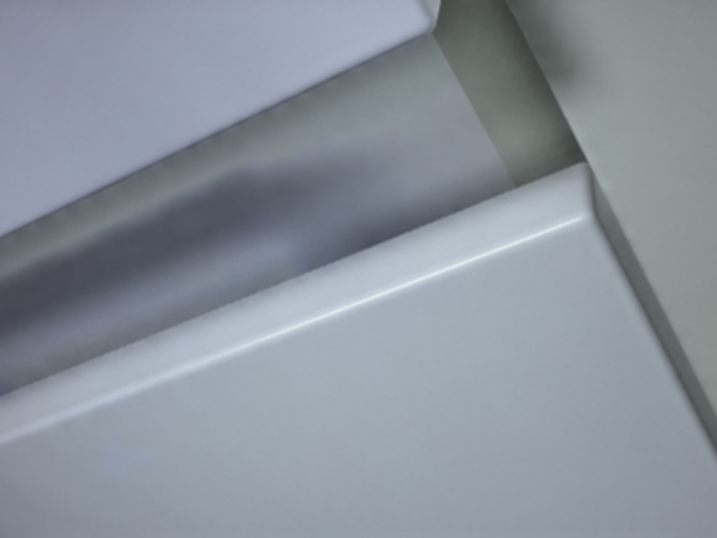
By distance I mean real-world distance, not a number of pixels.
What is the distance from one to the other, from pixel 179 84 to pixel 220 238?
2.65 inches

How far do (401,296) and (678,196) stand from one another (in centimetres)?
4.9

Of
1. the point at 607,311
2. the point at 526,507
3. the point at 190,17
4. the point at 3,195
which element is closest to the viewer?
the point at 190,17

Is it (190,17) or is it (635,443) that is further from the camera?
(635,443)

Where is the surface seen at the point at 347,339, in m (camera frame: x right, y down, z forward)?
(-0.002, 0.013, 0.196)

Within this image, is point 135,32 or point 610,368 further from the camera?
point 610,368

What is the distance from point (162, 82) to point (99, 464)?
0.103 meters

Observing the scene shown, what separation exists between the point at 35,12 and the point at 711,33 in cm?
9.3

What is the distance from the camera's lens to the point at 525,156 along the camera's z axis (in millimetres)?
193

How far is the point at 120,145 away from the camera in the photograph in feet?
0.506

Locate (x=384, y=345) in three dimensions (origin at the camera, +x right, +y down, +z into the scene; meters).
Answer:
(0.005, 0.014, 0.196)

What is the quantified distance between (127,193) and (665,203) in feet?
0.324

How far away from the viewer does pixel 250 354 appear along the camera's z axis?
20.1 centimetres

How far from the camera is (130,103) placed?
0.150m

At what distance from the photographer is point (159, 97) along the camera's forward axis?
14.9 centimetres

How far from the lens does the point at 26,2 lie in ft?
0.472

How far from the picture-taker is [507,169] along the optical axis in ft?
0.640

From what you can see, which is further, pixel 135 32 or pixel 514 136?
pixel 514 136

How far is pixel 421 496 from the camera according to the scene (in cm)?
21.6

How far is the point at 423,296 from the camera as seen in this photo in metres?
0.189

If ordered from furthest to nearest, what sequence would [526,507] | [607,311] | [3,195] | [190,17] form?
[526,507] > [607,311] > [3,195] > [190,17]

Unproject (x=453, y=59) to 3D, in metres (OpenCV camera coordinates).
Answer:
(0.016, -0.035, 0.184)

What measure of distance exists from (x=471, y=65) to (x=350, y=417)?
6.9 centimetres
